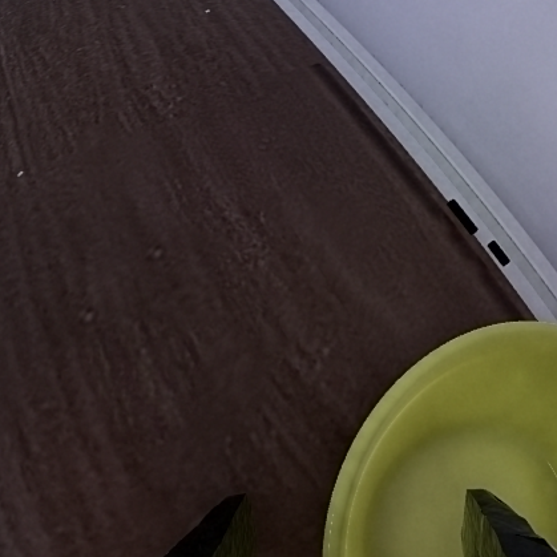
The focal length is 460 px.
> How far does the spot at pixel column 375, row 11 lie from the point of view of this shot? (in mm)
243 mm
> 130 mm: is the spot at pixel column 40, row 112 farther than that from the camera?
yes
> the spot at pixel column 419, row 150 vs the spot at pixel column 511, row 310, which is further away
the spot at pixel column 419, row 150
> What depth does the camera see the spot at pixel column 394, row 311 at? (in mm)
165 mm
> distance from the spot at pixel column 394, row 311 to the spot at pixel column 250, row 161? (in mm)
86 mm
